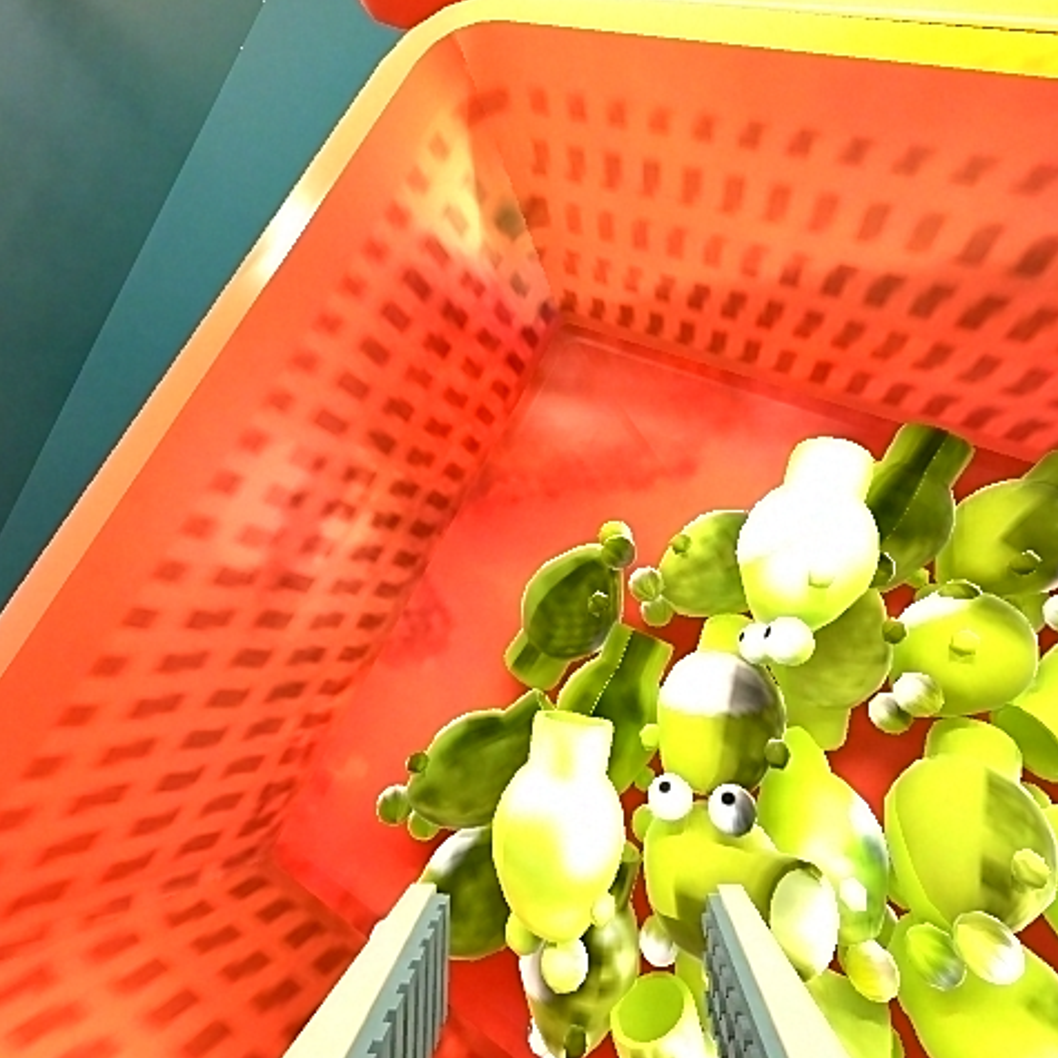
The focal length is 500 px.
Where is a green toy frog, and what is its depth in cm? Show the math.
Position in the image: (533, 827)
Edge pixels: (492, 851), (621, 851)
Size in pixels = 621 - 492 = 129 px
True size ≈ 3.0 cm
Distance from the camera = focal length * true size / size in pixels = 500 * 3.0 / 129 = 11.6 cm
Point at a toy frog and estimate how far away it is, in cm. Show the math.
Position in the image: (947, 829)
Edge pixels: (949, 717), (996, 984)
Size in pixels = sqrt((996 - 949)^2 + (984 - 717)^2) = 271 px
True size ≈ 5.7 cm
Distance from the camera = focal length * true size / size in pixels = 500 * 5.7 / 271 = 10.5 cm
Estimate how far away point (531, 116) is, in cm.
14.2
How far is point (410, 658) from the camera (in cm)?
18.1
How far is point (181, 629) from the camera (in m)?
0.125
